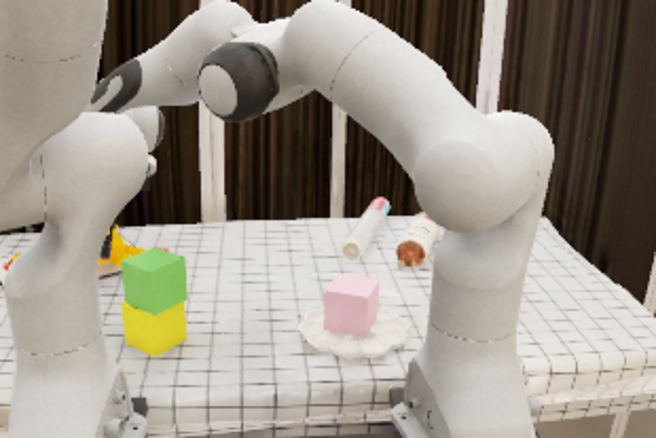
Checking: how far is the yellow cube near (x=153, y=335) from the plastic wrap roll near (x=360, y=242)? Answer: 51.4 cm
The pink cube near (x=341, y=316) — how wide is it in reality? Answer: 9.0 cm
